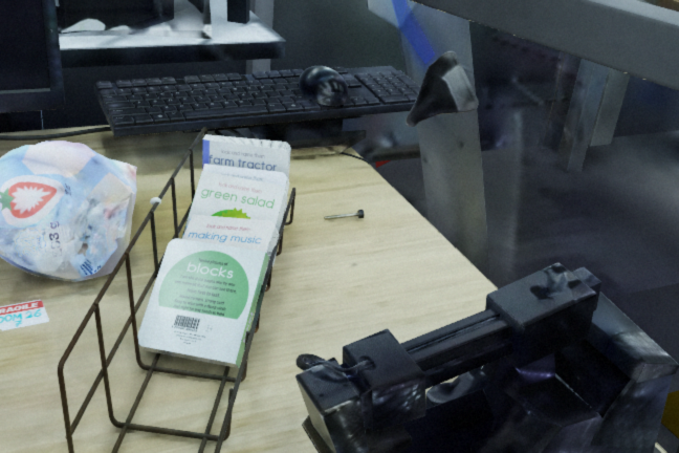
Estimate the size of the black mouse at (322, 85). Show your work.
Real size: about 6.6 cm
Edge pixels: (298, 85), (347, 85)
Size in pixels = 347 - 298 = 49 px
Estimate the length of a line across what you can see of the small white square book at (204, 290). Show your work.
Real size: about 10.2 cm
Edge pixels: (186, 358), (217, 244)
Size in pixels = sqrt((217 - 186)^2 + (358 - 244)^2) = 118 px
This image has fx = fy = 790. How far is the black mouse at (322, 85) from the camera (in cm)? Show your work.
Depth = focal length * real size / size in pixels = 790 * 6.6 / 49 = 106.4 cm
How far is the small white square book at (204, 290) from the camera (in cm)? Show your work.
Depth = focal length * real size / size in pixels = 790 * 10.2 / 118 = 68.3 cm
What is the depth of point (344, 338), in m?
0.712
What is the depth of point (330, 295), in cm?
77.0
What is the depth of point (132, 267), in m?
0.782
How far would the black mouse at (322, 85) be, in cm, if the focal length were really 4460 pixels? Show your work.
Depth = focal length * real size / size in pixels = 4460 * 6.6 / 49 = 600.7 cm
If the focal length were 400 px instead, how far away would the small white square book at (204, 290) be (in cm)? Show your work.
Depth = focal length * real size / size in pixels = 400 * 10.2 / 118 = 34.6 cm
